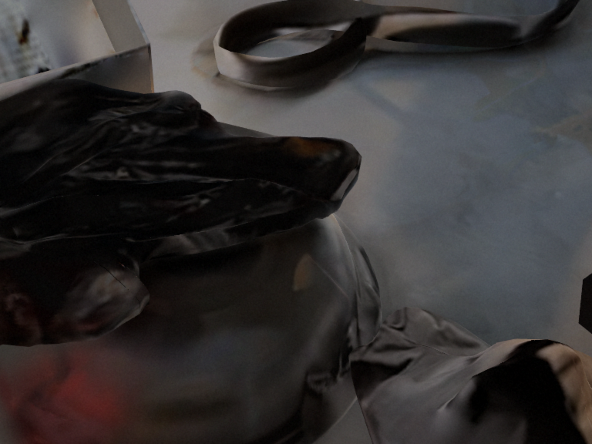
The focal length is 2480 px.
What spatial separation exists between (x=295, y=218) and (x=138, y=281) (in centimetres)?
9.1

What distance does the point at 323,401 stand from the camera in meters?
1.213

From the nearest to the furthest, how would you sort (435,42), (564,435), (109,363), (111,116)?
(564,435) → (109,363) → (111,116) → (435,42)

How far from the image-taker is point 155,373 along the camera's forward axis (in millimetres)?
1171

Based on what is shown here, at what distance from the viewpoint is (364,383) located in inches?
46.30

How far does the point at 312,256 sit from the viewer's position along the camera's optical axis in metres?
1.216

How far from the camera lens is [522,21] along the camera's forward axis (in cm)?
138.6

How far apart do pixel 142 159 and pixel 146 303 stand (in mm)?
87

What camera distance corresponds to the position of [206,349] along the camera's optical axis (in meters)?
1.174

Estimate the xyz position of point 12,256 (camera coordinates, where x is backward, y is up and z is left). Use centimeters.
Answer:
(-116.7, -1.6, 13.3)

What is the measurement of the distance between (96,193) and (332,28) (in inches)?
9.88

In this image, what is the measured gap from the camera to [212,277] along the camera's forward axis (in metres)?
1.186

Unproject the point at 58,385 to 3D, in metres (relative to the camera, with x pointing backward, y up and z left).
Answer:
(-1.178, -0.078, 0.113)

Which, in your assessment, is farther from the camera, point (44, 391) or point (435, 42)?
point (435, 42)

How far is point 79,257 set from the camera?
1.162m

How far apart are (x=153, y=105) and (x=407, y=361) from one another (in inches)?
7.46

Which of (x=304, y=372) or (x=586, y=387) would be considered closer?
(x=586, y=387)
